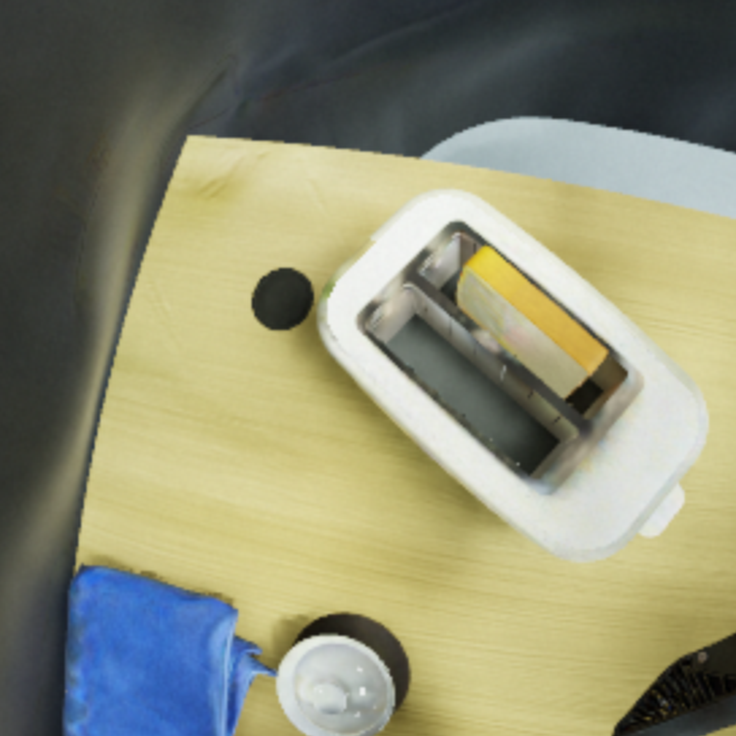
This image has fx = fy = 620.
Operator: Based on this photo, what's the distance between the spot at pixel column 631, row 550 and the white teacup lid seen at column 339, row 702?
A: 25 centimetres B: 13 centimetres
Robot: A
Operator: I'd like the distance from the camera to the white teacup lid seen at column 339, row 702.
A: 21 centimetres B: 39 centimetres
Robot: B
Operator: Please tell me the depth of the cream toaster seen at column 607, row 439 as seen from the camera.
A: 15 centimetres B: 7 centimetres C: 31 centimetres
Robot: C
Operator: In terms of distance from the camera, does the blue towel seen at column 131, row 631 exceed the spot at pixel column 507, row 447?
A: Yes B: No
Robot: A
Operator: In this picture, how far from the camera is the spot at pixel column 656, row 718?
A: 12 centimetres B: 18 centimetres
Robot: B
Operator: Does the spot at pixel column 142, row 512 lie farther from the camera than the spot at pixel column 404, row 285?
A: No B: Yes
Robot: B
Operator: What's the distance to the spot at pixel column 715, row 361 from the camera position?
A: 46 centimetres B: 32 centimetres
Robot: A
